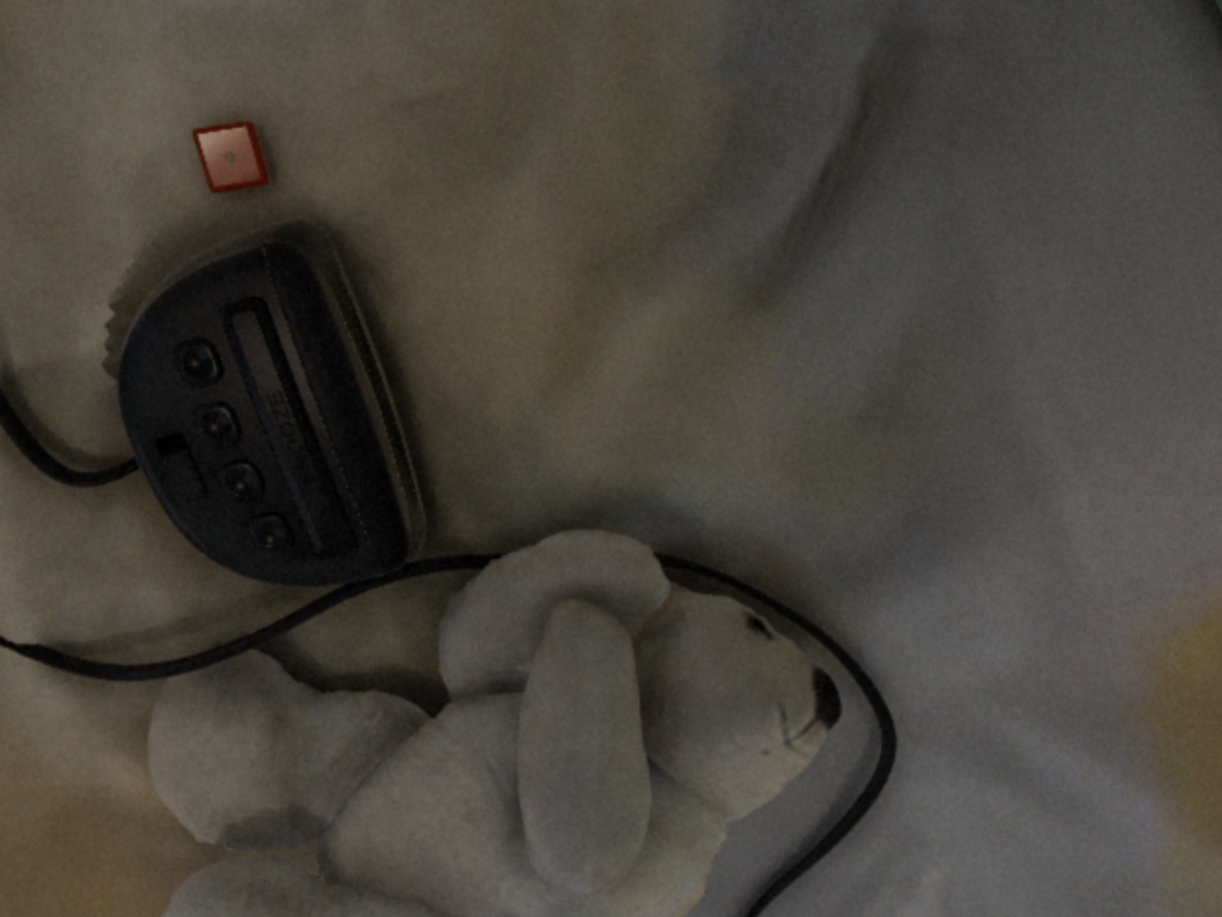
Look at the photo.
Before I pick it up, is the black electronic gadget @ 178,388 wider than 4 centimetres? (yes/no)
yes
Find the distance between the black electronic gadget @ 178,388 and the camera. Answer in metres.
0.187 metres
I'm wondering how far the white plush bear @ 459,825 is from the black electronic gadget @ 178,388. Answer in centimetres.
13.3 centimetres
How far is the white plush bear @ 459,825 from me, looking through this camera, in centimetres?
19.8 centimetres
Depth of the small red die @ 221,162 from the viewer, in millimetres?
193 millimetres
